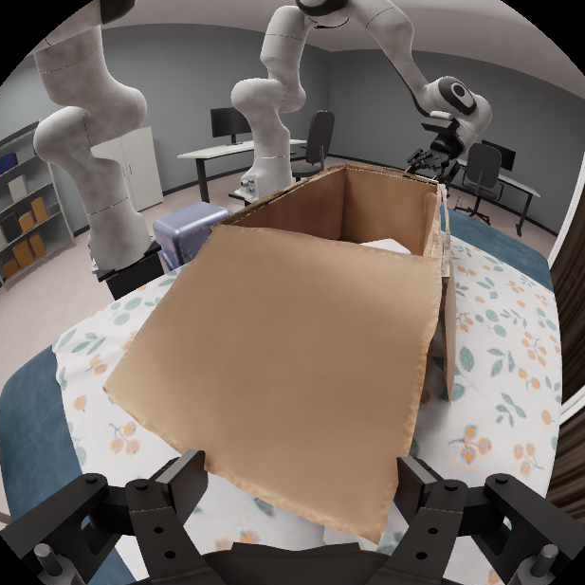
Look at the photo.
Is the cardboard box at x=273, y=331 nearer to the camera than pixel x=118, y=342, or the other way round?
Closer: the cardboard box at x=273, y=331
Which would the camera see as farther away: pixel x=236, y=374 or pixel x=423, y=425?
Pixel x=423, y=425 is the more distant one.
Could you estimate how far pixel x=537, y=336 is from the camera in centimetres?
The depth is 31.5 centimeters.
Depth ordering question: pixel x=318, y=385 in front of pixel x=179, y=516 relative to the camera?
nope
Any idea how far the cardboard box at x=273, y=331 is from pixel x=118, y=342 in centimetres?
I get 31.7 centimeters.
